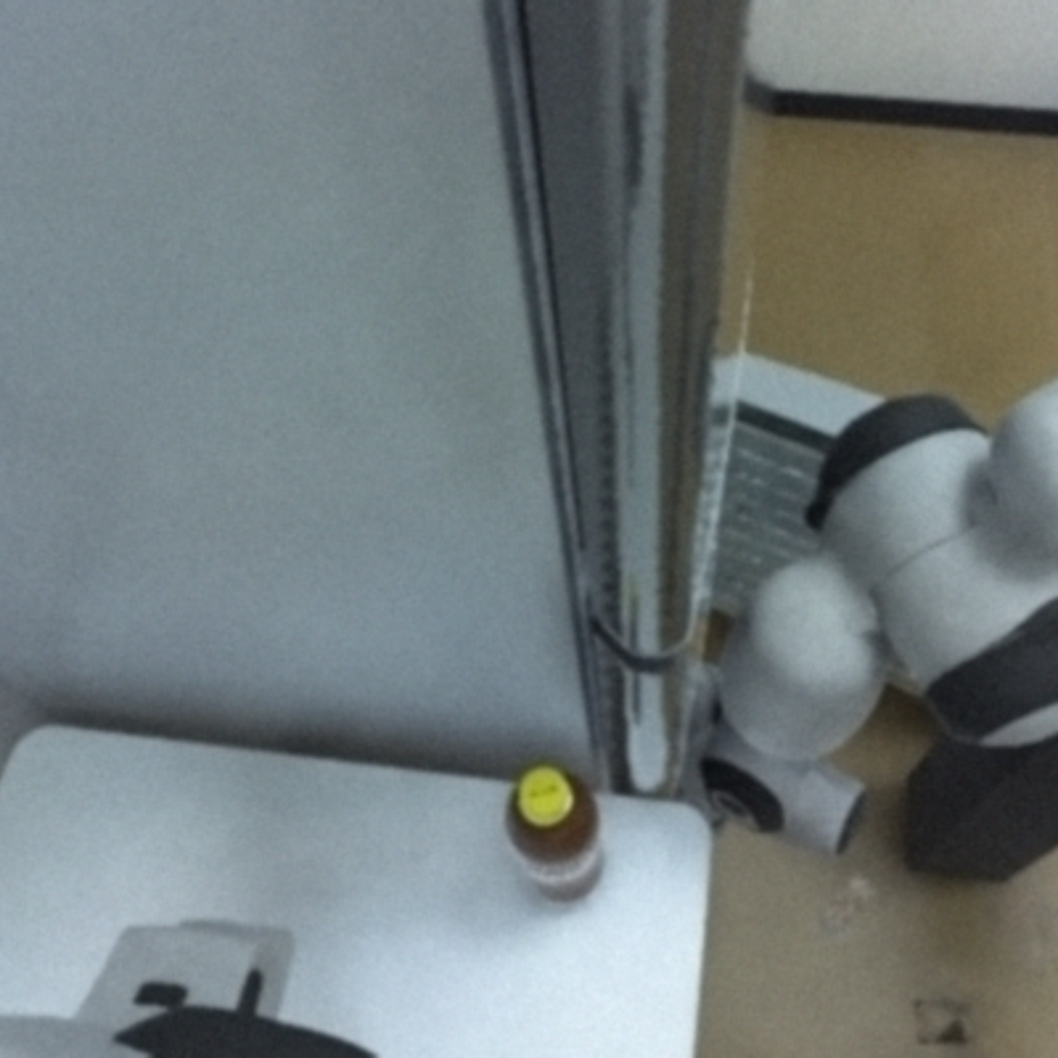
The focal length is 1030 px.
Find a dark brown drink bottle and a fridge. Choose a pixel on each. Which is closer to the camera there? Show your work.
Dark brown drink bottle: pixel (569, 879), depth: about 74.9 cm
Fridge: pixel (683, 128), depth: about 27.1 cm
Comparison: 27.1 < 74.9
Closer to the camera: fridge
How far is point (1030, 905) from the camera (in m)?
1.507
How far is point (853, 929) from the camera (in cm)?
149.3
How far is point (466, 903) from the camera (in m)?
0.818
